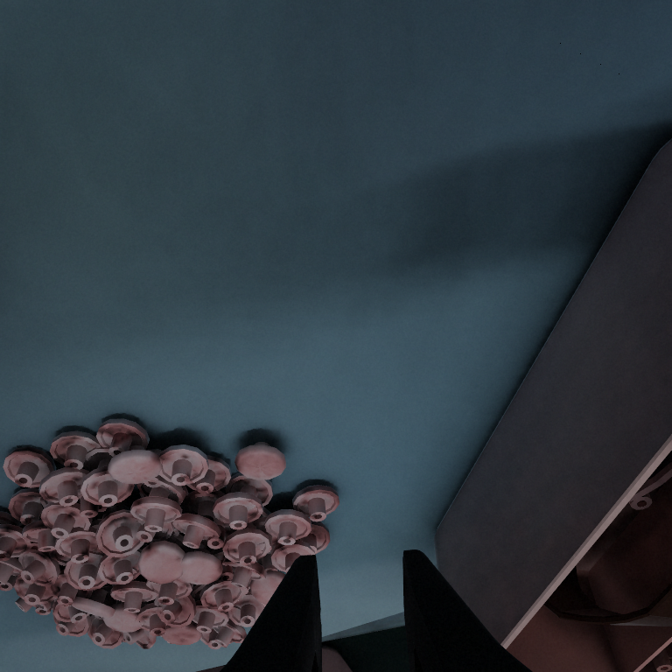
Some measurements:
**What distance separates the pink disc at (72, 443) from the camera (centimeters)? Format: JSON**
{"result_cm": 20.5}

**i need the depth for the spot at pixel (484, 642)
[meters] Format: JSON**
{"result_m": 0.075}

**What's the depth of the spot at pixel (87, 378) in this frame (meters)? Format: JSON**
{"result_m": 0.194}

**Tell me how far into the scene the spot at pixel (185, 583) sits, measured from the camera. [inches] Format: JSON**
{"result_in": 9.0}

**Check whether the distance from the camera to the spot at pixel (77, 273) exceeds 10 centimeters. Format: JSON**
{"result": true}

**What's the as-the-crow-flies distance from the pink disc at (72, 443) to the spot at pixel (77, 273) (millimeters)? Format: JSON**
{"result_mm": 61}

